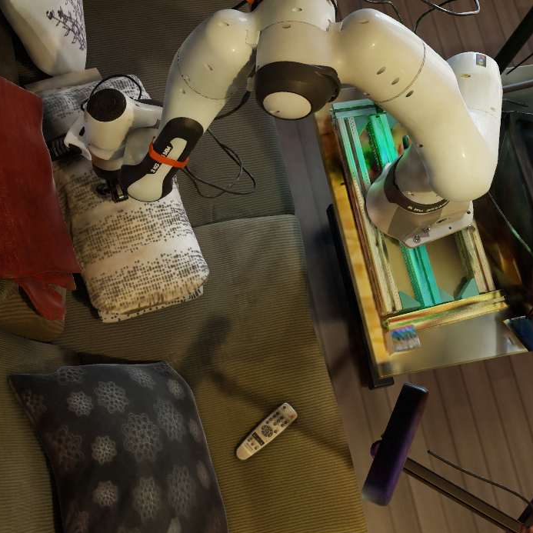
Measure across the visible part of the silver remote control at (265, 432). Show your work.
Actual span ≈ 16.9 cm
Endpoints: (239, 459), (292, 407)
Span in pixels = √((292 - 239)² + (459 - 407)²) = 74 px
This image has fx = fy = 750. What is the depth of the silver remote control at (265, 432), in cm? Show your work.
Depth = focal length · actual span / span in pixels = 750 · 16.9 / 74 = 171.3 cm
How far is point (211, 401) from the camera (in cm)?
175.4
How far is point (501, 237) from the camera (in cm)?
160.8
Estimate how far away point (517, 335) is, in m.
1.508
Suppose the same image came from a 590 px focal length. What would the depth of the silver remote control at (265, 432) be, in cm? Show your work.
Depth = focal length · actual span / span in pixels = 590 · 16.9 / 74 = 134.7 cm
